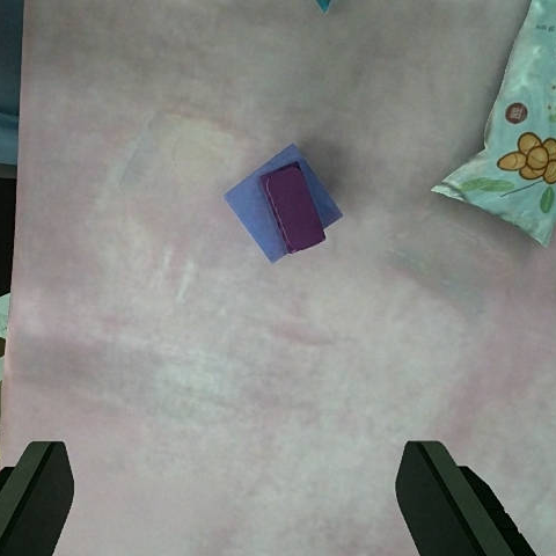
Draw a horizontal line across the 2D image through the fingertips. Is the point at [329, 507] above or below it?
In the 2D image, the point at [329, 507] is below the fingertips.
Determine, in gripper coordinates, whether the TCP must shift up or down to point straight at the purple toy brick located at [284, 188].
Move up.
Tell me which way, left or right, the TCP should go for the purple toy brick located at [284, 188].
Right for the purple toy brick located at [284, 188].
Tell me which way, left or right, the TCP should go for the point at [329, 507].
Right for the point at [329, 507].
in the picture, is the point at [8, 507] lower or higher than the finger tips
In the picture, the point at [8, 507] appears lower than the finger tips.
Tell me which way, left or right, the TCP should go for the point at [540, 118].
Right for the point at [540, 118].
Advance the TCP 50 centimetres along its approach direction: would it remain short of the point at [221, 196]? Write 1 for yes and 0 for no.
0
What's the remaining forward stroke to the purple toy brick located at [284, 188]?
That'd be 0.189 metres.
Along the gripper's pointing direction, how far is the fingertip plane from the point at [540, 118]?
About 0.249 metres.
